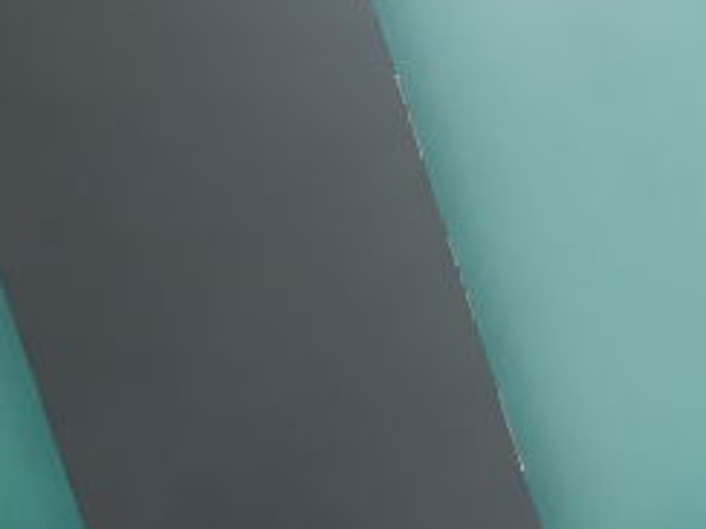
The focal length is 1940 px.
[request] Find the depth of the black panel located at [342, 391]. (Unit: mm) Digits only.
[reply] 138
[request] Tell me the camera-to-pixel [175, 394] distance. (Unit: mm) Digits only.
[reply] 139
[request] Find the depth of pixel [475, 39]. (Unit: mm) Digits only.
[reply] 139
